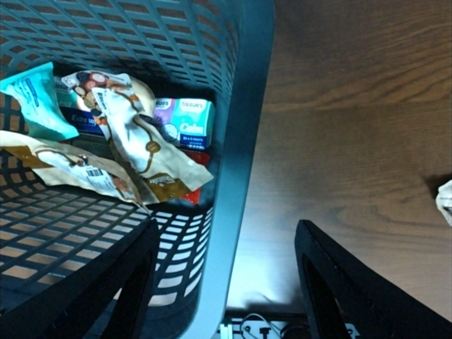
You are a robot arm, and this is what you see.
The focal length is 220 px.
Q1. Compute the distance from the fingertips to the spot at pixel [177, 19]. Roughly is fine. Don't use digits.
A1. Twenty centimetres

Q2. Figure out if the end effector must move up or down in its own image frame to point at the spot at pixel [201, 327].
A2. Down

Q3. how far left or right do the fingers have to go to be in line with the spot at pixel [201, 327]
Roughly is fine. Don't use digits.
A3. Left by two centimetres

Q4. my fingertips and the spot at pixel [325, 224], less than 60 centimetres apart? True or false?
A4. True

